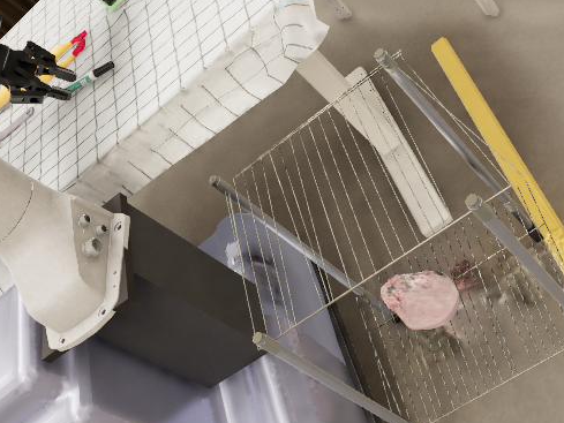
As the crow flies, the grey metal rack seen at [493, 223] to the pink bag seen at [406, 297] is 0.5 m.
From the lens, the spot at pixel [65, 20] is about 1.6 m away.
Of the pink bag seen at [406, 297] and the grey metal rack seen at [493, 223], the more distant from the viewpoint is the pink bag.
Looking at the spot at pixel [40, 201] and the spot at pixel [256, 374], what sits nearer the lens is the spot at pixel [40, 201].
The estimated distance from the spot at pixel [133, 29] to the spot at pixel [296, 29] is 0.4 m.
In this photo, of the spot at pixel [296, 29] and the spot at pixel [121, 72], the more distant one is the spot at pixel [121, 72].
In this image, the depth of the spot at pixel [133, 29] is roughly 1.4 m.
